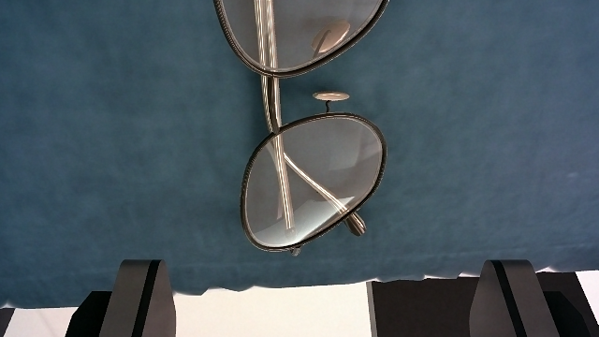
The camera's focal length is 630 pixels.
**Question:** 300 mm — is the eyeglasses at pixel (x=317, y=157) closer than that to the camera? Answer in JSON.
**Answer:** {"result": true}

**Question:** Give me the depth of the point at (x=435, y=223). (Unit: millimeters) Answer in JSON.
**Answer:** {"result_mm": 229}

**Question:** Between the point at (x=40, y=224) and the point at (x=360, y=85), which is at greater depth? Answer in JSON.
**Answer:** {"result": "point at (x=40, y=224)"}

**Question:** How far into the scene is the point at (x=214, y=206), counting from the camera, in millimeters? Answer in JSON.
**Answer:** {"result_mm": 224}

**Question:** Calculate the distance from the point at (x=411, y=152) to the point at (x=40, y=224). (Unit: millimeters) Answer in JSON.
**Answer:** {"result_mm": 136}

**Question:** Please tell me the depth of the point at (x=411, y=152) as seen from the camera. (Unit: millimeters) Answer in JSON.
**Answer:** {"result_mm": 208}

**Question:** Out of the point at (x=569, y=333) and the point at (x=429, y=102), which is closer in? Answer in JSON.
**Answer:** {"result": "point at (x=569, y=333)"}

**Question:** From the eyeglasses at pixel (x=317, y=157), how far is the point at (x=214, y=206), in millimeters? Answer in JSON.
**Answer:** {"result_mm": 56}

